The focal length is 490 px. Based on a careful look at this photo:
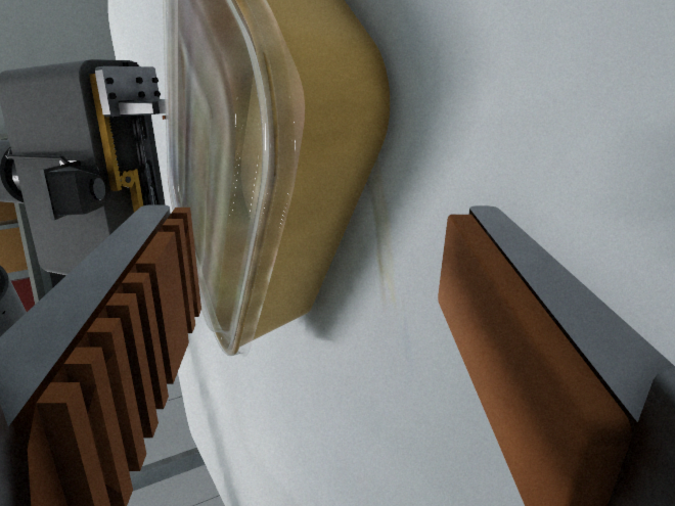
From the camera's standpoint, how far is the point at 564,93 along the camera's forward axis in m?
0.09

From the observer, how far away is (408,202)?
14.3cm

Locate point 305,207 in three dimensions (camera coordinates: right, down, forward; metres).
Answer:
(-0.010, -0.014, 0.150)

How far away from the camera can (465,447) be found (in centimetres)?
14.2

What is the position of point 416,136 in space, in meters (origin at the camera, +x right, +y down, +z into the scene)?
(0.021, -0.032, 0.133)

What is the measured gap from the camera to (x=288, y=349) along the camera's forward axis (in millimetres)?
275

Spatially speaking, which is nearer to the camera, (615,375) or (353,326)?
(615,375)

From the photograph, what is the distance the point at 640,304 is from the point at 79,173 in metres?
0.26

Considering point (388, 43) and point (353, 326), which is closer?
point (388, 43)

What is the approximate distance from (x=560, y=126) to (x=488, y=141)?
1.9cm

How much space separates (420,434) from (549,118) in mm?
110

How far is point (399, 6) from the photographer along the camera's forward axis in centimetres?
12.9

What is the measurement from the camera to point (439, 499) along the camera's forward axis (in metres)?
0.16

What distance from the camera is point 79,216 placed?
301mm

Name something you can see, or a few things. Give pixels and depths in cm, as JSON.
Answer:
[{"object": "clear takeout box lid", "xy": [235, 240], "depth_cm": 16.3}]

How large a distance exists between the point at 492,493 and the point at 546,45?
0.368ft

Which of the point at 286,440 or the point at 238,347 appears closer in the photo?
the point at 238,347

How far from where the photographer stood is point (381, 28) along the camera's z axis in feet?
0.45
